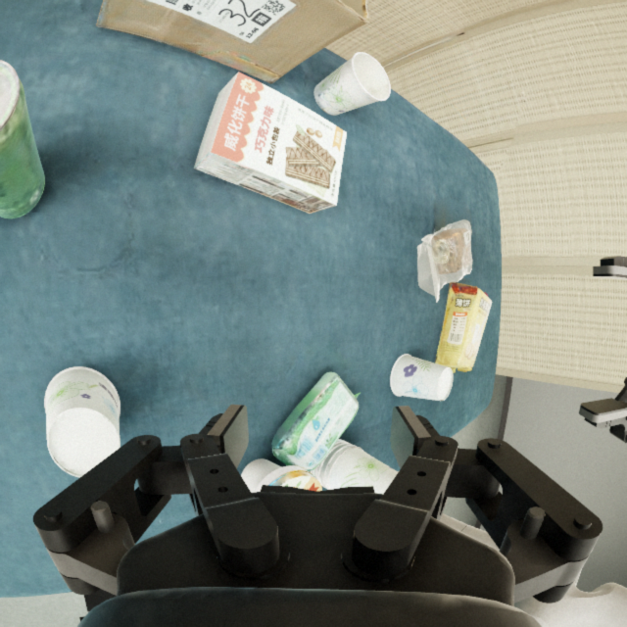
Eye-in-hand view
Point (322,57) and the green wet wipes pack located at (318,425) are 50.7 cm apart.
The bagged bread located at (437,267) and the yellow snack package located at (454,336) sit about 15.3 cm from each other.
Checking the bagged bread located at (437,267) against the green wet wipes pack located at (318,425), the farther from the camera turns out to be the bagged bread.
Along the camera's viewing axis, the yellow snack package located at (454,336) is 57.6 cm out.
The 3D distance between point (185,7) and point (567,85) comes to 124.0 cm.
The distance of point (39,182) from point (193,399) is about 24.3 cm.
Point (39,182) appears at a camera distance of 17.0 cm.
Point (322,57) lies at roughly 37.2 cm from the camera.
